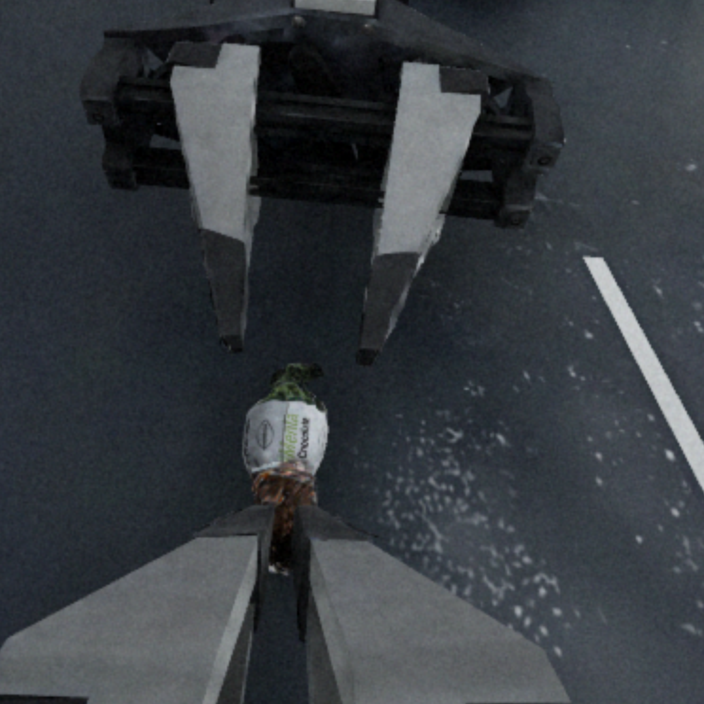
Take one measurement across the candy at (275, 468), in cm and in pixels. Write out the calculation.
Physical size: about 1.8 cm
Opposite edges: (246, 468), (317, 468)
Size in the image = 317 - 246 = 71 px
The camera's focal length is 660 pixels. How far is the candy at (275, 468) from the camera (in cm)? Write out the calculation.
Distance from the camera = focal length * physical size / size in the image = 660 * 1.8 / 71 = 16.7 cm
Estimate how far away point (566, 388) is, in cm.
23.6
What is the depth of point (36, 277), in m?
0.25
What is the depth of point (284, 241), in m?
0.28
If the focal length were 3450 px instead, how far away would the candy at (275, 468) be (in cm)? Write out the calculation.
Distance from the camera = focal length * physical size / size in the image = 3450 * 1.8 / 71 = 87.5 cm
